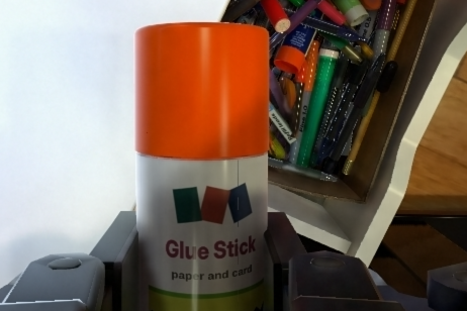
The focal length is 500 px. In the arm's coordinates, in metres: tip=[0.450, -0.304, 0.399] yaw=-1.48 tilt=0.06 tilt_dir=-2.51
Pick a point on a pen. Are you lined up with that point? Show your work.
Pen: pixel (297, 170)
Spot straight below the gripper: (200, 107)
Error right in the picture ≈ 0.094 m
Error up in the picture ≈ -0.058 m
Picture right, in the arm's axes = (cos(yaw), sin(yaw)) = (cos(-1.48), sin(-1.48)) = (0.091, -0.996)
Picture up, in the arm's axes = (-sin(yaw), cos(yaw)) = (0.996, 0.091)
Move = error right × picture right + error up × picture up = 0.094 × (0.091, -0.996) + (-0.058) × (0.996, 0.091) = (-0.049, -0.099) m
New position = tip + move = (0.450, -0.304) + (-0.049, -0.099) = (0.401, -0.403) m
Distance to move = √((-0.049)² + (-0.099)²) = 0.110 m
Lined up (within 0.02 m)? 0.110 ≥ 0.02, so no
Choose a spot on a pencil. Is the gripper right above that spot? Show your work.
Pencil: pixel (350, 159)
Spot straight below the gripper: (200, 107)
Error right in the picture ≈ 0.149 m
Error up in the picture ≈ -0.050 m
Picture right, in the arm's axes = (cos(yaw), sin(yaw)) = (cos(-1.48), sin(-1.48)) = (0.091, -0.996)
Picture up, in the arm's axes = (-sin(yaw), cos(yaw)) = (0.996, 0.091)
Move = error right × picture right + error up × picture up = 0.149 × (0.091, -0.996) + (-0.050) × (0.996, 0.091) = (-0.036, -0.153) m
New position = tip + move = (0.450, -0.304) + (-0.036, -0.153) = (0.414, -0.457) m
Distance to move = √((-0.036)² + (-0.153)²) = 0.157 m
Lined up (within 0.02 m)? 0.157 ≥ 0.02, so no
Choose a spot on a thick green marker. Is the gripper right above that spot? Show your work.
Thick green marker: pixel (311, 121)
Spot straight below the gripper: (200, 107)
Error right in the picture ≈ 0.112 m
Error up in the picture ≈ -0.014 m
Picture right, in the arm's axes = (cos(yaw), sin(yaw)) = (cos(-1.48), sin(-1.48)) = (0.091, -0.996)
Picture up, in the arm's axes = (-sin(yaw), cos(yaw)) = (0.996, 0.091)
Move = error right × picture right + error up × picture up = 0.112 × (0.091, -0.996) + (-0.014) × (0.996, 0.091) = (-0.004, -0.113) m
New position = tip + move = (0.450, -0.304) + (-0.004, -0.113) = (0.446, -0.417) m
Distance to move = √((-0.004)² + (-0.113)²) = 0.113 m
Lined up (within 0.02 m)? 0.113 ≥ 0.02, so no
